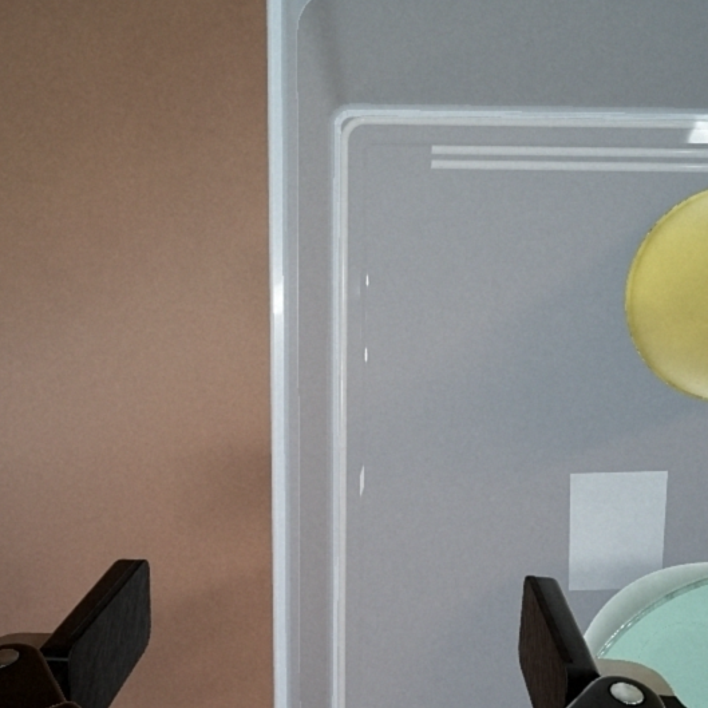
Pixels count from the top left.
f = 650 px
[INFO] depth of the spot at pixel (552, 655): 11.8 centimeters.
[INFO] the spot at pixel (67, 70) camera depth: 23.5 centimeters.
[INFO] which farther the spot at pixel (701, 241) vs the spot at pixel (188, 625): The spot at pixel (188, 625).
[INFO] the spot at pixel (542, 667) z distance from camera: 12.4 centimeters.
